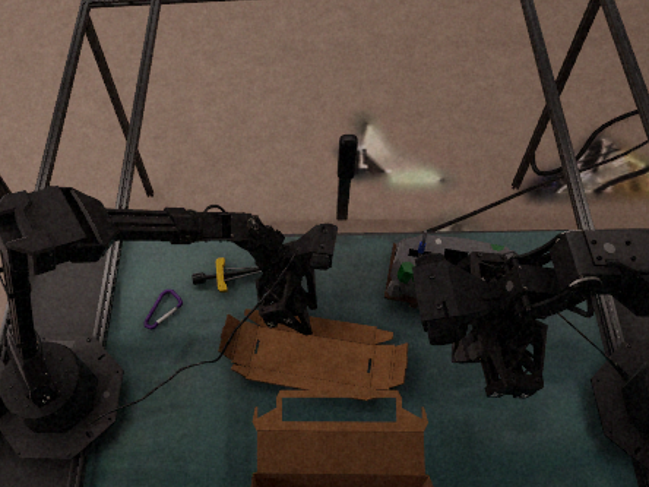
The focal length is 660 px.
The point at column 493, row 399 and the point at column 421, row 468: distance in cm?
27
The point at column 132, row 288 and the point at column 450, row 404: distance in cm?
58
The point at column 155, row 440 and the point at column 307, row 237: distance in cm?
40
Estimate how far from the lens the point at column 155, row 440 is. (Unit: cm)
102
